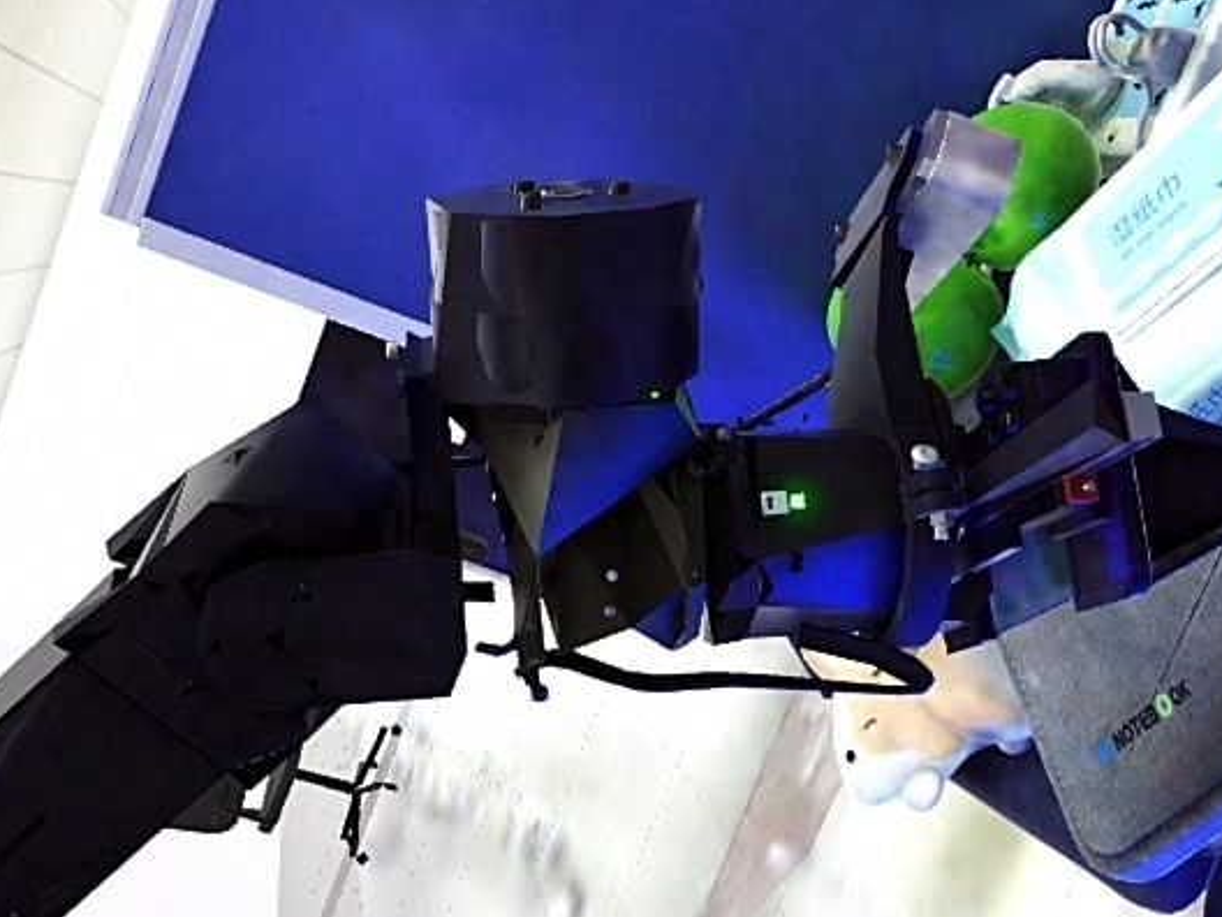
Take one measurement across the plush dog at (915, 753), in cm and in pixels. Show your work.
True size ≈ 10.5 cm
Endpoints: (836, 751), (967, 755)
Size in the image = sqrt((967 - 836)^2 + (755 - 751)^2) = 131 px
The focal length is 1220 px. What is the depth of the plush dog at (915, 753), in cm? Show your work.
Distance from the camera = focal length * true size / size in the image = 1220 * 10.5 / 131 = 97.8 cm
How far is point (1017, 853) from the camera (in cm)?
161.6
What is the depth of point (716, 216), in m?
0.615
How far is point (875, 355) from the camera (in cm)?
29.8
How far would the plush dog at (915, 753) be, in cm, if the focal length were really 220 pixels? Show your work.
Distance from the camera = focal length * true size / size in the image = 220 * 10.5 / 131 = 17.6 cm
